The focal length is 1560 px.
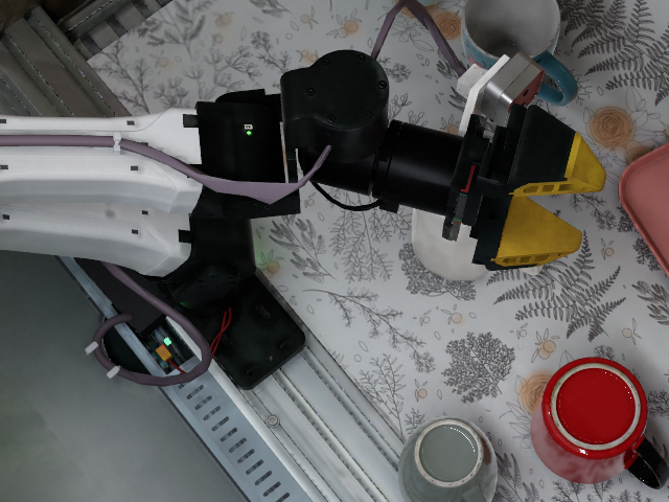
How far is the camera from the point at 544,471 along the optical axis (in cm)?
127.8

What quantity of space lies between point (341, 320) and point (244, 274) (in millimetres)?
132

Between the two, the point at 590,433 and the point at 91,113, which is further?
the point at 91,113

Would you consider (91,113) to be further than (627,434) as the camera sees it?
Yes

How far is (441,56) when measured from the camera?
55.38 inches

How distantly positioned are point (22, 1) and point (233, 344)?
386mm

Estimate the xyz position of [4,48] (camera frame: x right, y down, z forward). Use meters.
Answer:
(-0.304, -0.186, 1.436)

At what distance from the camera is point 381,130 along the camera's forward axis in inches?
40.67

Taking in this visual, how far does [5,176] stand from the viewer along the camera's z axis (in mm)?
1025

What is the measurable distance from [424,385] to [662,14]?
1.337 ft

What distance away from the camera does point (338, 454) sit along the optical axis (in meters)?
1.303

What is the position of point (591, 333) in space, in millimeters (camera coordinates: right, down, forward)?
(217, 69, 1315)

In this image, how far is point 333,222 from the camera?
1.360 meters

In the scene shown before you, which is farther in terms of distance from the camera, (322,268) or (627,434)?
(322,268)

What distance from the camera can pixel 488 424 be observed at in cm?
129.3

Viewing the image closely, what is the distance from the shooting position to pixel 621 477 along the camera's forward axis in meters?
1.273

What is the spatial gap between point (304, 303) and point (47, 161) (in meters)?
0.360
